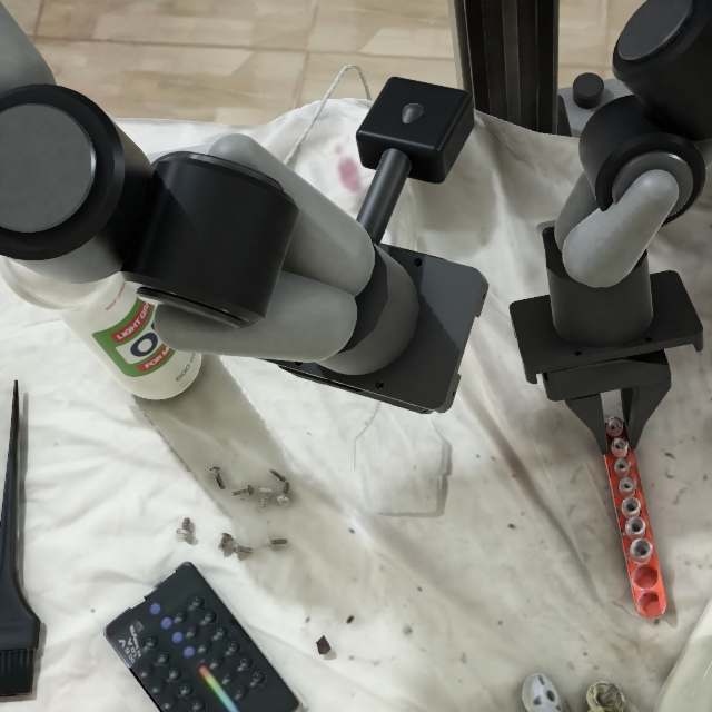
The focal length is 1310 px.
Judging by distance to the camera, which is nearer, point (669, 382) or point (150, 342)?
point (669, 382)

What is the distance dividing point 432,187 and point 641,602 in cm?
30.8

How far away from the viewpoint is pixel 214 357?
88.8 cm

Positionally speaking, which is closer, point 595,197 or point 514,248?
point 595,197

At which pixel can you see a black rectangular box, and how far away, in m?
(158, 643), 0.806 m

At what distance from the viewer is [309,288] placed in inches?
20.43

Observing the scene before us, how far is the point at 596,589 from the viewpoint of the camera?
800mm

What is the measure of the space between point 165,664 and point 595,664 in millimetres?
260

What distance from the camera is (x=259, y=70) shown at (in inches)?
79.85

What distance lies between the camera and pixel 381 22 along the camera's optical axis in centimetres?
202.8

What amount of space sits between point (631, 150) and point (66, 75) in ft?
5.137

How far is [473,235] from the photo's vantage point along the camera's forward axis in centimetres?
88.8

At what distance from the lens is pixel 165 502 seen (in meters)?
0.859

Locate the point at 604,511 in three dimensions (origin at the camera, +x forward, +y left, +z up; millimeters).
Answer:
(815, -154, -96)

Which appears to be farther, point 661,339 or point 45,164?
point 661,339

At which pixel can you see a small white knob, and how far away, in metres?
[543, 699], 0.766 metres

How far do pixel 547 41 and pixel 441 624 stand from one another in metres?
0.700

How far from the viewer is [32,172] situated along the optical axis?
17.99 inches

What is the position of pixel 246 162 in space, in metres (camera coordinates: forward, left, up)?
(0.498, 0.042, 0.073)
